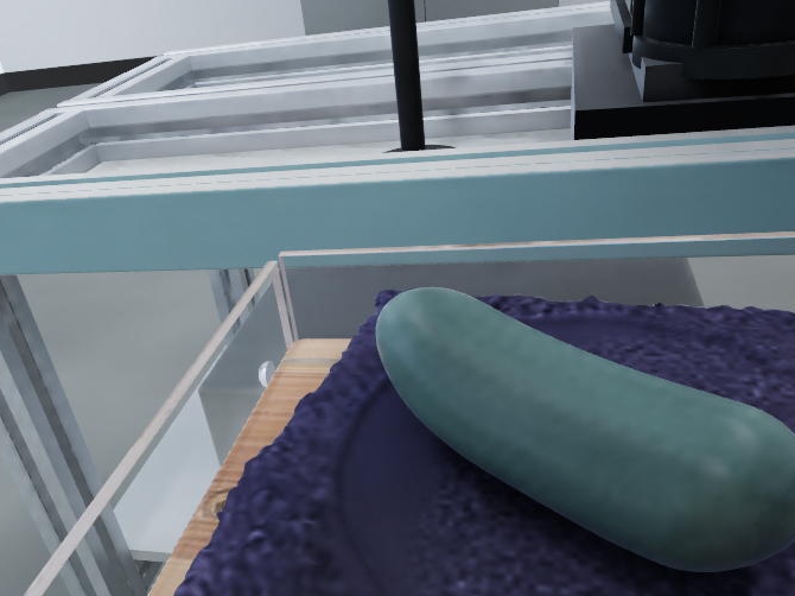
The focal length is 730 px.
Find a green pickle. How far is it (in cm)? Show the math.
Location: (535, 432)
Endpoints: (558, 512), (617, 363)
Span in pixels = sqrt((617 - 558)^2 + (512 - 363)^2) = 160 px
Physical span: about 2.3 cm
Distance = focal length * physical span / span in pixels = 730 * 2.3 / 160 = 10.5 cm
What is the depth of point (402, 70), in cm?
39.0
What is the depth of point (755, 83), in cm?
30.1
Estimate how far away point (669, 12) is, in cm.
30.4
